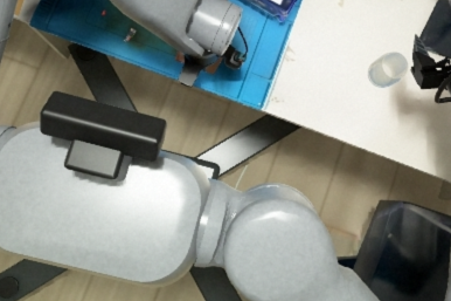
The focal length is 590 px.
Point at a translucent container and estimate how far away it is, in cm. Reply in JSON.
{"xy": [391, 62], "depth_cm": 115.2}
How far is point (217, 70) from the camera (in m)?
1.12
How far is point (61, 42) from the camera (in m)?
1.76
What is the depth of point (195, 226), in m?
0.61
